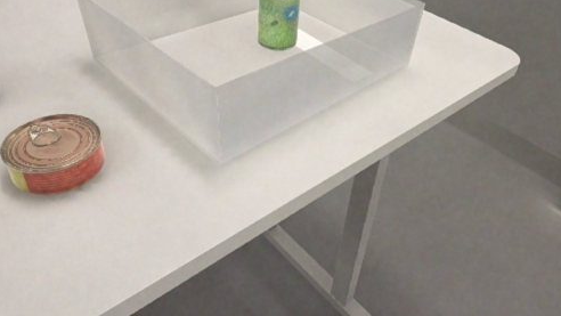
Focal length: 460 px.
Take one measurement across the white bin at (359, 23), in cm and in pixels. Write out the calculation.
Actual span ≈ 36.9 cm
Edge pixels: (121, 82), (419, 26)
Span in the image = √((419 − 121)² + (82 − 26)²) = 303 px
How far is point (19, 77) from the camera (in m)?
0.525
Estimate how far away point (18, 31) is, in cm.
60.6
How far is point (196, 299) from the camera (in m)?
1.164
